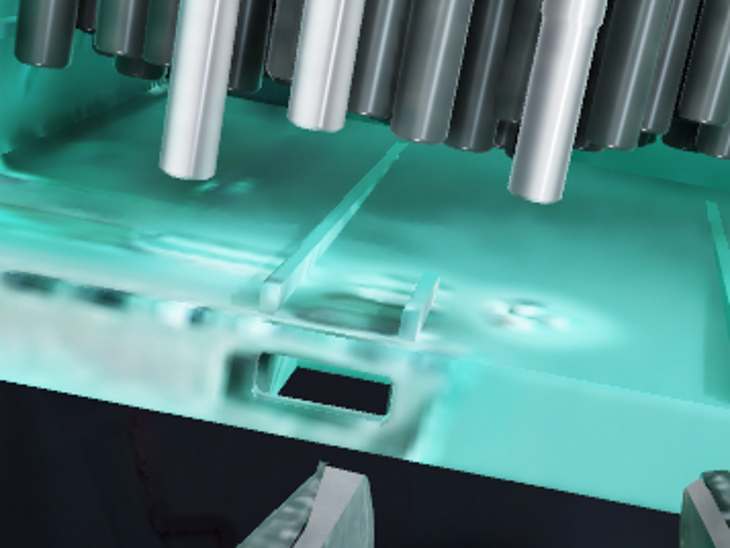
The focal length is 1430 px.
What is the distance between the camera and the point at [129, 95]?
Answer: 33.1 cm
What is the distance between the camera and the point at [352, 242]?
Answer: 25.8 cm
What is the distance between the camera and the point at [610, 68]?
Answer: 24.9 cm
